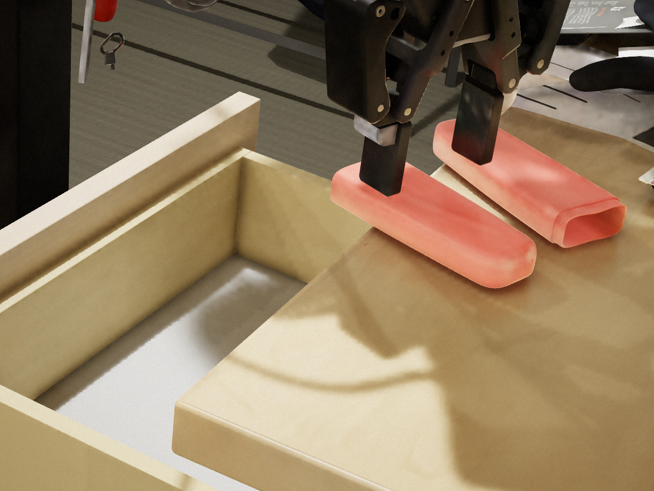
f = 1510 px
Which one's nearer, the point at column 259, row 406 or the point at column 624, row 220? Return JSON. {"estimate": "point at column 259, row 406"}
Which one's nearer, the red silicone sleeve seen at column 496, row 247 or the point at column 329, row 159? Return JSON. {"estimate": "red silicone sleeve seen at column 496, row 247"}
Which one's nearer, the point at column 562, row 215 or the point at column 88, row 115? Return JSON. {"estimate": "point at column 562, row 215"}
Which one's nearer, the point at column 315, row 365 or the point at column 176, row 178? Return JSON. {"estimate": "point at column 315, row 365"}
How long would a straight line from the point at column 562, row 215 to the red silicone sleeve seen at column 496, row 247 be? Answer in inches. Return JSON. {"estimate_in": 2.1}
